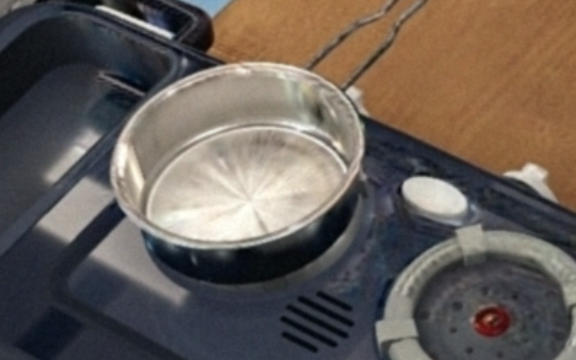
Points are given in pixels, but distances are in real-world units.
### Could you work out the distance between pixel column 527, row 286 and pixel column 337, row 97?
105 millimeters

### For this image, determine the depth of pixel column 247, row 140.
756 millimeters

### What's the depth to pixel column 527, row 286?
697 millimeters

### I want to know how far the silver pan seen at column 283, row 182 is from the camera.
737 millimeters

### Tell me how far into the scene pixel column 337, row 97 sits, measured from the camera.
723 millimeters

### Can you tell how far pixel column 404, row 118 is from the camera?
824 millimeters

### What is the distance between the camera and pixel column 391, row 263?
717 millimeters

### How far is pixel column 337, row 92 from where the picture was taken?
725 millimeters

